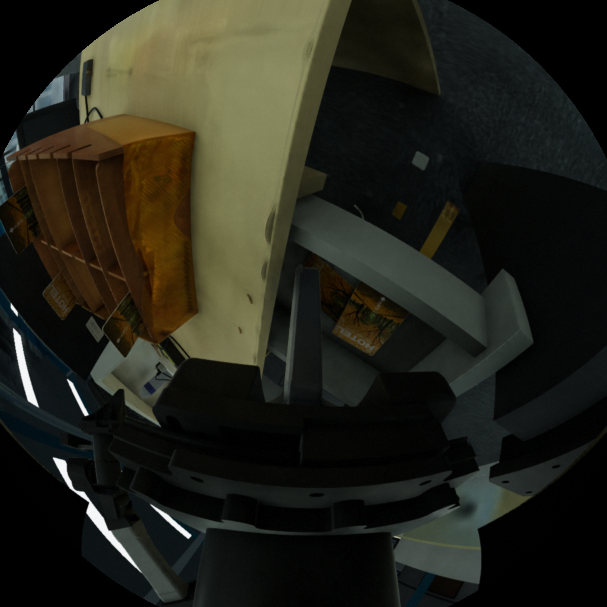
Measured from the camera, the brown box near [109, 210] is 9 cm away.
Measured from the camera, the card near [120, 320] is 15 cm away.
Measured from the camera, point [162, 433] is 4 cm away.
